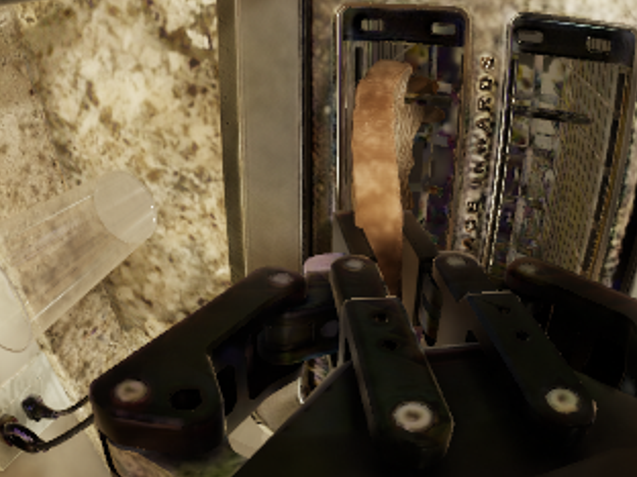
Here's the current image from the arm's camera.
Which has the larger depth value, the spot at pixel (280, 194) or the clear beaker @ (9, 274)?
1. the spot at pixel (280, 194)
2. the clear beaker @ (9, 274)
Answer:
2.
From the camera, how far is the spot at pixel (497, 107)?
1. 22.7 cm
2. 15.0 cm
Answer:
2.
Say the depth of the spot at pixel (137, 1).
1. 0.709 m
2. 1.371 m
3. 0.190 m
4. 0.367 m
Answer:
4.
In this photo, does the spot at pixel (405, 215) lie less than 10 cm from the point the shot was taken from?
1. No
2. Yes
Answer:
1.
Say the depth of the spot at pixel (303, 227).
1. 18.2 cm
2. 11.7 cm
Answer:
1.
